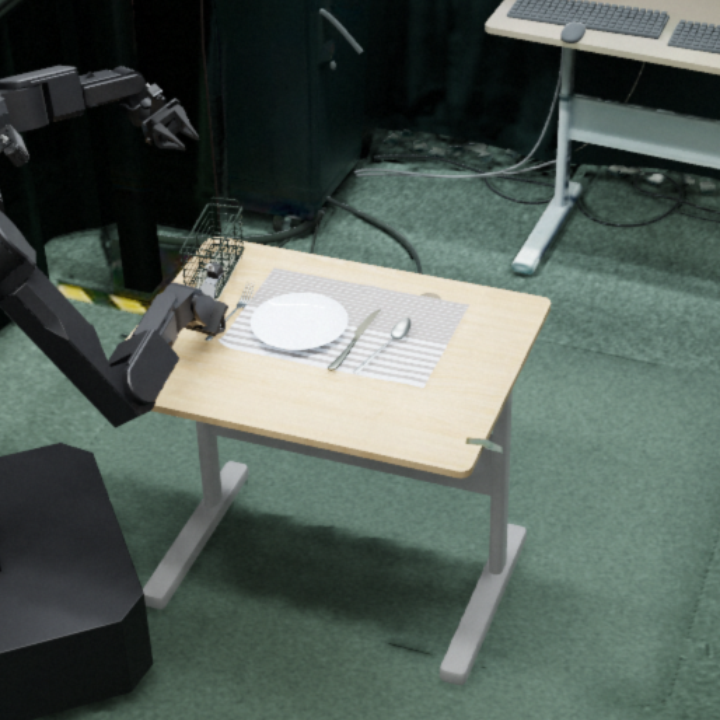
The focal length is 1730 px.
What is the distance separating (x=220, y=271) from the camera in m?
3.504

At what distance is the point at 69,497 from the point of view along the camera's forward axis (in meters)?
3.802

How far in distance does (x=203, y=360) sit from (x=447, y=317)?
20.38 inches

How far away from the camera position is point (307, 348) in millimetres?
3515

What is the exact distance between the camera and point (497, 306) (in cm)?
364.4

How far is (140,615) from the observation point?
11.721 ft

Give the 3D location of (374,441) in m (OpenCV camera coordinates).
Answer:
(0.028, 0.156, 3.293)

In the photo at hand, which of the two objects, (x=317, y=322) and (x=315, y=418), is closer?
(x=315, y=418)

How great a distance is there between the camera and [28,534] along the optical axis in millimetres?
3711

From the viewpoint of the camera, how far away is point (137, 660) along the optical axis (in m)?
3.613

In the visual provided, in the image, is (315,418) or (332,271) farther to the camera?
(332,271)

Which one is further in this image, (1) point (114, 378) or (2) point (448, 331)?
(2) point (448, 331)

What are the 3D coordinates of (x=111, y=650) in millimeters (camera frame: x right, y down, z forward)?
(-506, 592, 3535)

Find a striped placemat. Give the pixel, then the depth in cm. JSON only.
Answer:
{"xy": [441, 317], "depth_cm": 361.2}

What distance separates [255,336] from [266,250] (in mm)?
331

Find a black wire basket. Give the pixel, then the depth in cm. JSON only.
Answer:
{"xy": [231, 262], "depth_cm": 378.6}

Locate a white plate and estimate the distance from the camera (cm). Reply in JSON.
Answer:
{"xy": [311, 331], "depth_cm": 357.8}

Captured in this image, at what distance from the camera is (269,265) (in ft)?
12.430

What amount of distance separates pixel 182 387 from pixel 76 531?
0.485 meters

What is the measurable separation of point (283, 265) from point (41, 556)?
811 mm
